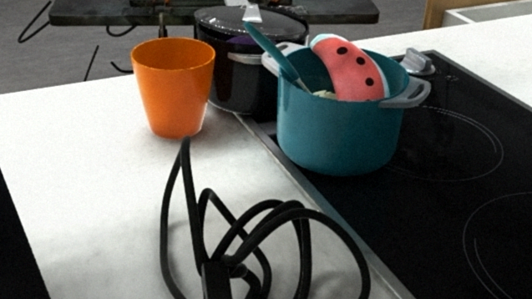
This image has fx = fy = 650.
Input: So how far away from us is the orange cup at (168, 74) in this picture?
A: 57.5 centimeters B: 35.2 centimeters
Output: A: 57.5 centimeters
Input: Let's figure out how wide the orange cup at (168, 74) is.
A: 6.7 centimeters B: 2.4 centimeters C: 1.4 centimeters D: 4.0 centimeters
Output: A: 6.7 centimeters
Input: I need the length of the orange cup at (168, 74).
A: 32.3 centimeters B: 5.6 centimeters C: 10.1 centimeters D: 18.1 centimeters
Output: C: 10.1 centimeters
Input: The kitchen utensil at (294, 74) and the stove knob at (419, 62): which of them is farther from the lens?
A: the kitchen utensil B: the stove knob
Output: B: the stove knob
